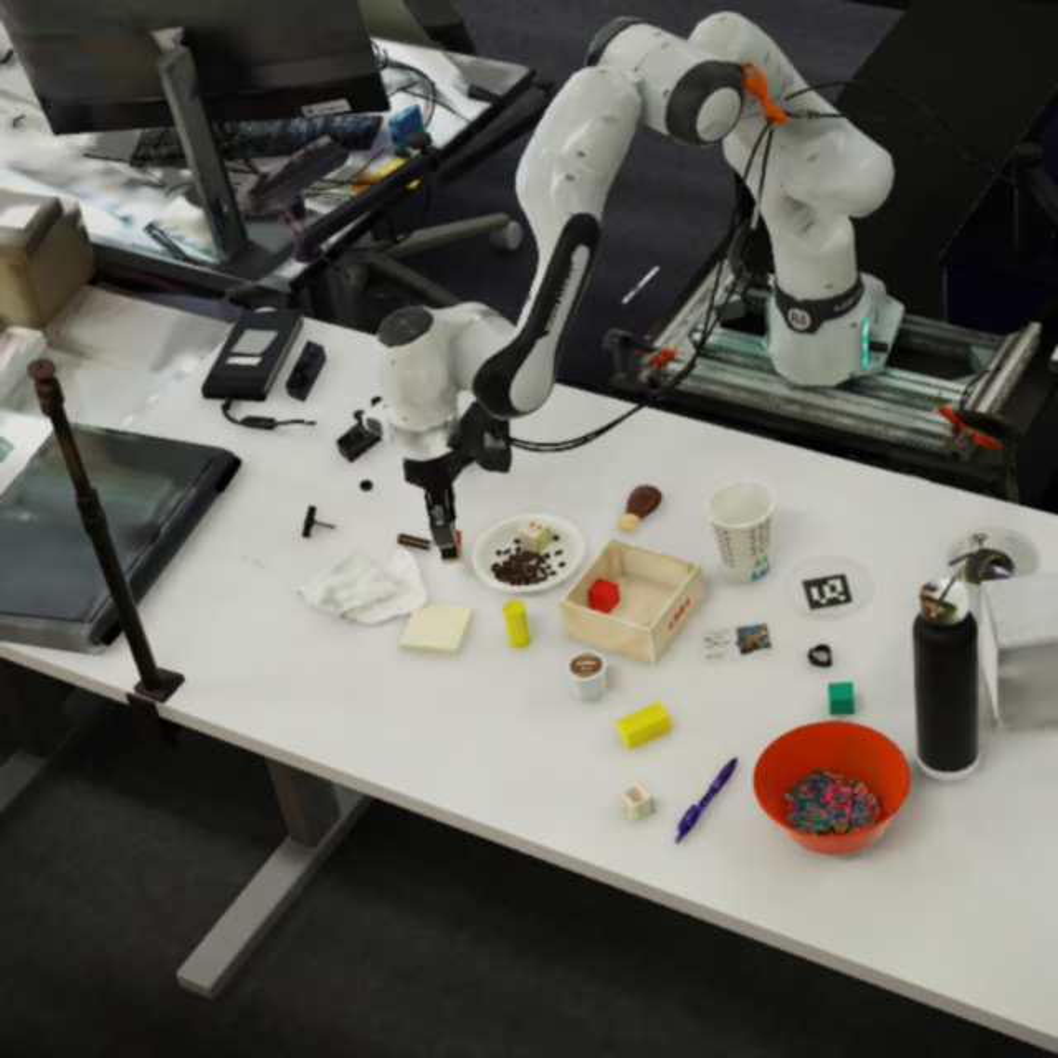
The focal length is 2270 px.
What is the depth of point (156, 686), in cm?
291.1
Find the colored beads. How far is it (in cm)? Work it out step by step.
Location: (819, 802)
Edges: (788, 800), (875, 800)
Apparent size = 875 - 788 = 87 px
True size: about 9.9 cm
Depth = focal length * true size / apparent size = 2270 * 9.9 / 87 = 258.3 cm
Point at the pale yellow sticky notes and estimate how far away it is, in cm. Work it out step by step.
Location: (420, 629)
Edges: (406, 626), (467, 631)
Apparent size = sqrt((467 - 406)^2 + (631 - 626)^2) = 61 px
True size: about 8.1 cm
Depth = focal length * true size / apparent size = 2270 * 8.1 / 61 = 301.4 cm
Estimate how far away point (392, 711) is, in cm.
283.4
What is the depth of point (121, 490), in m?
3.19
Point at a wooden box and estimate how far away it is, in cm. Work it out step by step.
Location: (645, 632)
Edges: (575, 581), (690, 619)
Apparent size = sqrt((690 - 575)^2 + (619 - 581)^2) = 121 px
True size: about 15.4 cm
Depth = focal length * true size / apparent size = 2270 * 15.4 / 121 = 288.9 cm
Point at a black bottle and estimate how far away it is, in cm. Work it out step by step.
Location: (938, 729)
Edges: (914, 673), (978, 672)
Apparent size = sqrt((978 - 914)^2 + (673 - 672)^2) = 64 px
True size: about 7.0 cm
Depth = focal length * true size / apparent size = 2270 * 7.0 / 64 = 248.3 cm
